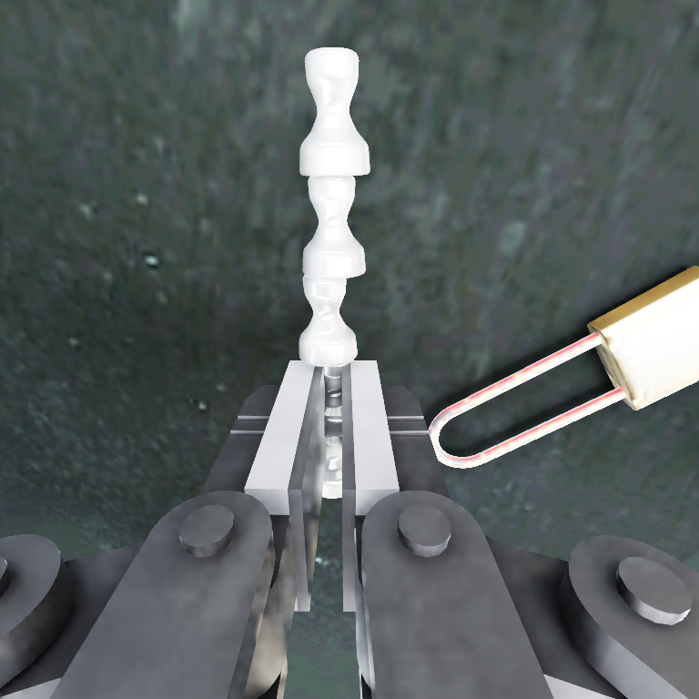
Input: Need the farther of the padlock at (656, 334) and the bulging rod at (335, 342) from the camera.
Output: padlock
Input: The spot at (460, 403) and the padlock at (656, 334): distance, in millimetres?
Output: 65
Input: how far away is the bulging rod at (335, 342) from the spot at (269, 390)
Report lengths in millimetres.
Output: 16
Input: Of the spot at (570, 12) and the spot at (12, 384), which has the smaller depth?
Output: spot at (570, 12)
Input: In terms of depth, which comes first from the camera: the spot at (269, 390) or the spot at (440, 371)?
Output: spot at (269, 390)
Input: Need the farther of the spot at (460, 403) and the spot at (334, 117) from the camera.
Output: spot at (460, 403)
